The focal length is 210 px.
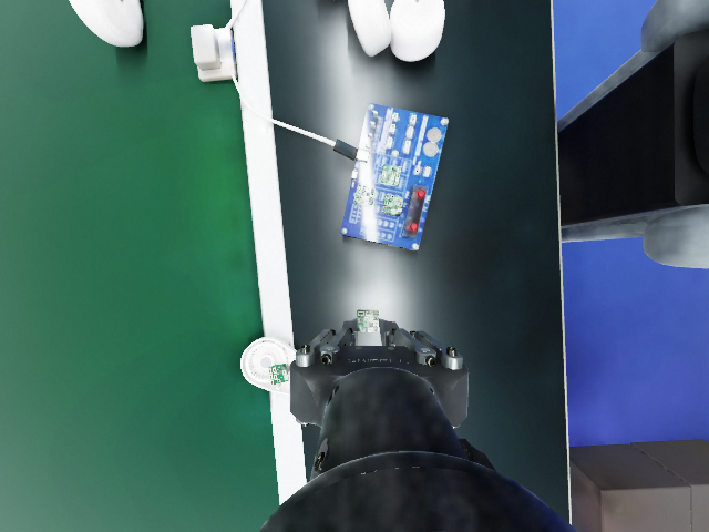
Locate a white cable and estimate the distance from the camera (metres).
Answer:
(341,147), 0.259 metres

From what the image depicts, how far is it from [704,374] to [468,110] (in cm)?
183.9

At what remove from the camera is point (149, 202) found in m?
0.296

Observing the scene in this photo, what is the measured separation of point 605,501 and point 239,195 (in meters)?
1.663

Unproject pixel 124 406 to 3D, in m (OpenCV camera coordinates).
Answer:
(-0.334, 0.203, 0.310)

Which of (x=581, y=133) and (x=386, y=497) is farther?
(x=581, y=133)

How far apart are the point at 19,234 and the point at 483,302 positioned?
0.657m

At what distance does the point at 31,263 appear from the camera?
304 mm

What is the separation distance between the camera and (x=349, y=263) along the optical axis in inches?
11.47

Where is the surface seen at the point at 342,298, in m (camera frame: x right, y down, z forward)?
(-0.016, 0.045, 0.294)

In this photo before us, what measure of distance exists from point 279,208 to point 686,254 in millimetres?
423

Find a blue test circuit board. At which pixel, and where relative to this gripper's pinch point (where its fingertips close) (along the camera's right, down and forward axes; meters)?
[418, 145], offset (0.065, -0.208, 0.037)

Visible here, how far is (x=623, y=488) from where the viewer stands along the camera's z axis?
2.822 ft

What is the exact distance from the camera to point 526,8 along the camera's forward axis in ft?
0.889

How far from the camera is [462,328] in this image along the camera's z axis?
0.291 meters

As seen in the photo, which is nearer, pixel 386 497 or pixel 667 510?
pixel 386 497

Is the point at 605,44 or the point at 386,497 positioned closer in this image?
the point at 386,497

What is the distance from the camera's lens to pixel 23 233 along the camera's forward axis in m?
0.303

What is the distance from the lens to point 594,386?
1037 mm
